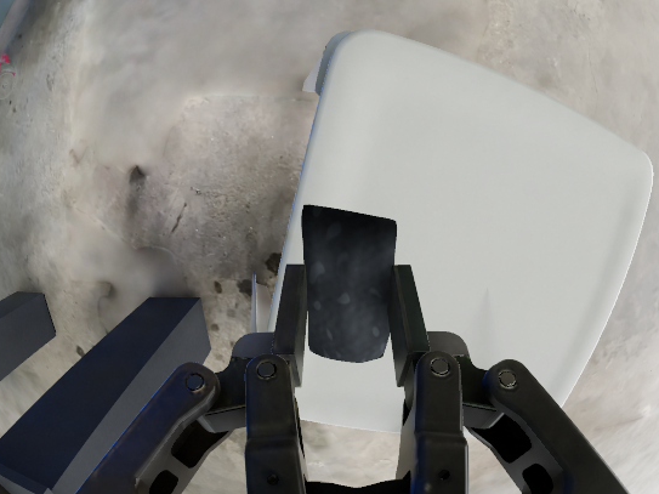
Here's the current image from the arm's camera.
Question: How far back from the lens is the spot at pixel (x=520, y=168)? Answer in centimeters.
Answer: 23.4 cm.

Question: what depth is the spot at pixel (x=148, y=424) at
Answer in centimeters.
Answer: 6.9 cm.

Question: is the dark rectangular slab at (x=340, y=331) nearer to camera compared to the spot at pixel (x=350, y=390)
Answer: Yes.

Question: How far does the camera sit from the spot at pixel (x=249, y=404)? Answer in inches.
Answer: 3.0 in.

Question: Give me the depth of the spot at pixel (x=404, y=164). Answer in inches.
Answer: 9.2 in.

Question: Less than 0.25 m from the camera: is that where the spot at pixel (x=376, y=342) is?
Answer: Yes.

